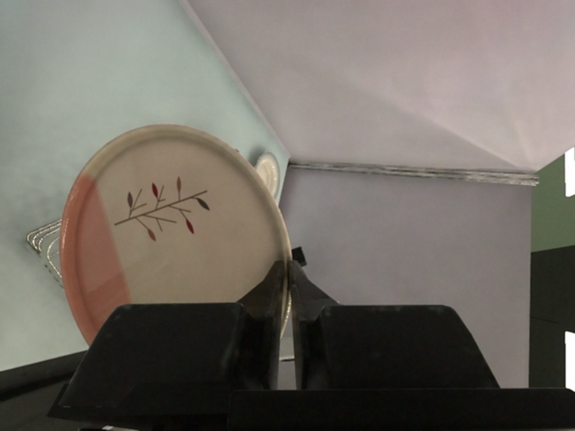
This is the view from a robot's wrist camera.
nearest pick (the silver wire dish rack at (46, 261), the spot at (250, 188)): The spot at (250, 188)
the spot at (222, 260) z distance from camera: 167 mm
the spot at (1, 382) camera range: 334 mm
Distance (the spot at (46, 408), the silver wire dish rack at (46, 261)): 295 mm
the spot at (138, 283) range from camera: 191 mm
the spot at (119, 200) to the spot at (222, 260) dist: 104 mm
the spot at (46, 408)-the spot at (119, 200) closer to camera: The spot at (119, 200)
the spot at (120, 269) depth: 195 mm
